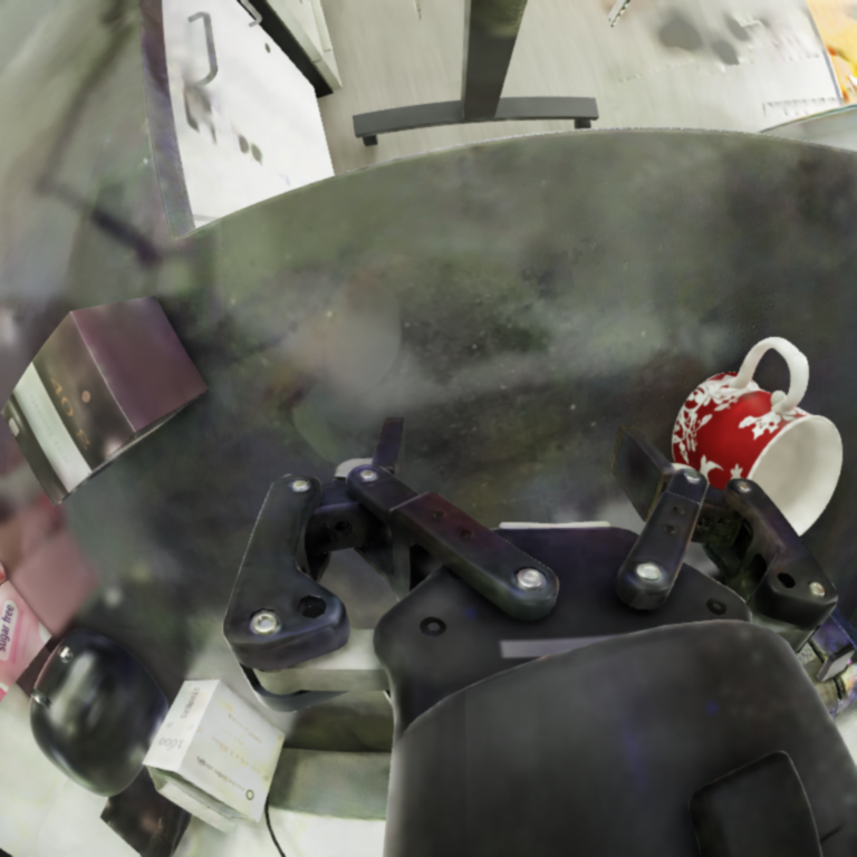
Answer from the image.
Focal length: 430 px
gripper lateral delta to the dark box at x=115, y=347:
22 centimetres to the left
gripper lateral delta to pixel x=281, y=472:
14 centimetres to the left
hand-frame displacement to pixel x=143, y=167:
24 centimetres to the left, then 15 centimetres up, then 12 centimetres forward
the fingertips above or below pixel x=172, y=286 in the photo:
below
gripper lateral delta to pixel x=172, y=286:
22 centimetres to the left
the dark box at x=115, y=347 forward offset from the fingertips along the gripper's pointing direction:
4 centimetres
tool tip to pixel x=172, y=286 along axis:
11 centimetres
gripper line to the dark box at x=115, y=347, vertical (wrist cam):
3 centimetres up
